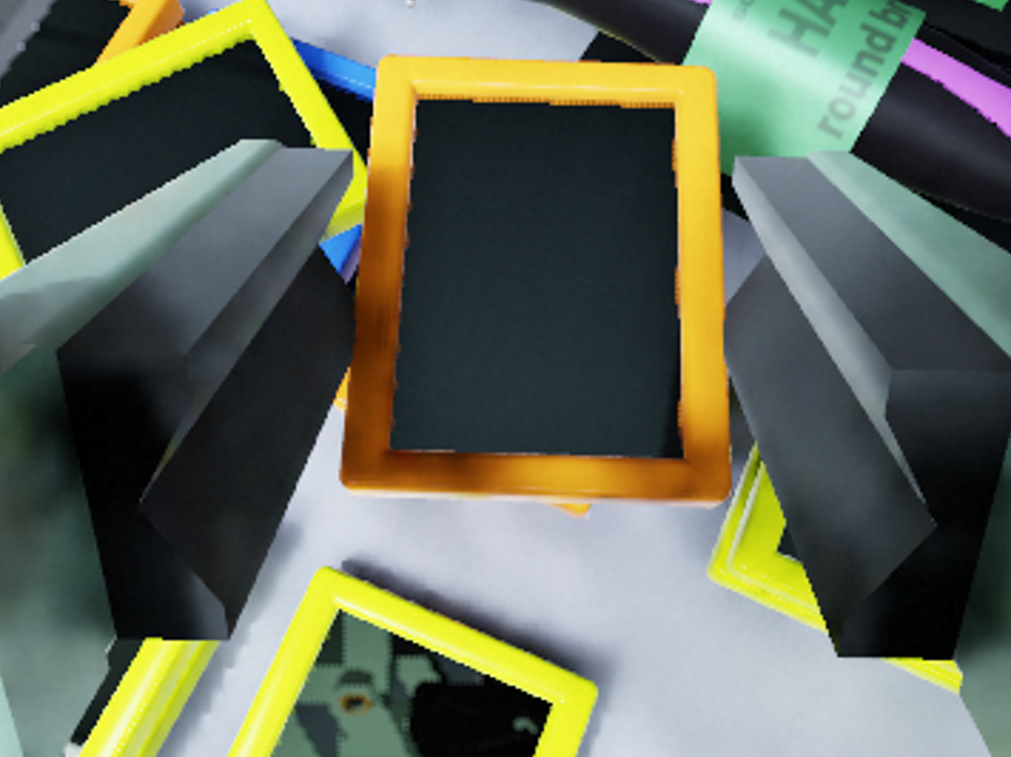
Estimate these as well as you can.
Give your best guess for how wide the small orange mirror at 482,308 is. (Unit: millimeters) 41 mm.
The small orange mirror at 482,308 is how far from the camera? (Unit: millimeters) 104 mm.
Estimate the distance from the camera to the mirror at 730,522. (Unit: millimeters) 129 mm.
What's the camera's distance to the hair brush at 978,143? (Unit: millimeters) 134 mm.
